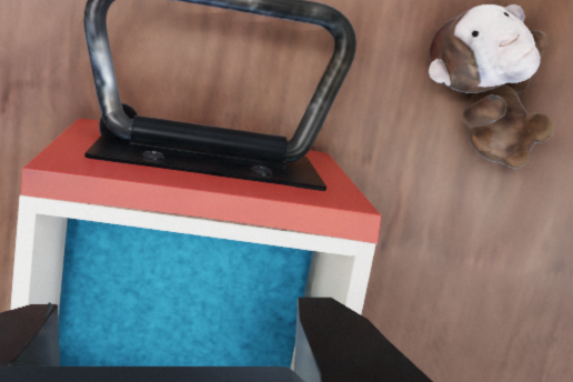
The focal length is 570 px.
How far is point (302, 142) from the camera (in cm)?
21.7
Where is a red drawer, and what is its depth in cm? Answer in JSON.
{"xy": [190, 183], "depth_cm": 18.4}
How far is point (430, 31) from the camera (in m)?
0.252
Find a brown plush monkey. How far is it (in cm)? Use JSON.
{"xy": [464, 58], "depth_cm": 22.7}
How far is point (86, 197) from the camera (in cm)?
17.9
